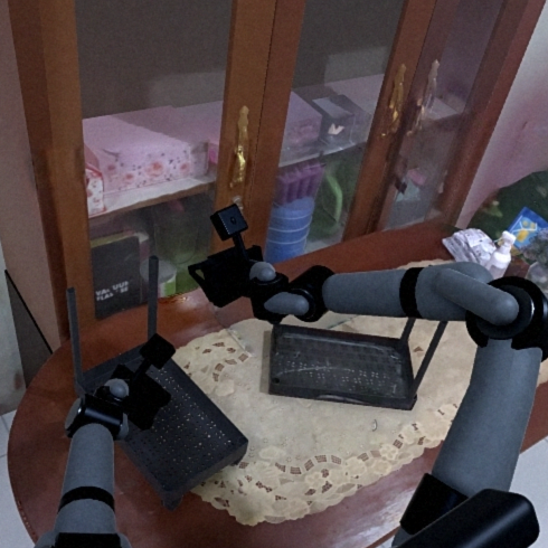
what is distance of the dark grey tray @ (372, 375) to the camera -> 131.4 cm.
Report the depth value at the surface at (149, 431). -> 110.3 cm.
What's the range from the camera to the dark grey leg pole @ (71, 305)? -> 101.1 cm.
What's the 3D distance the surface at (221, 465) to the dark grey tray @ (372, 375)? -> 39.4 cm.
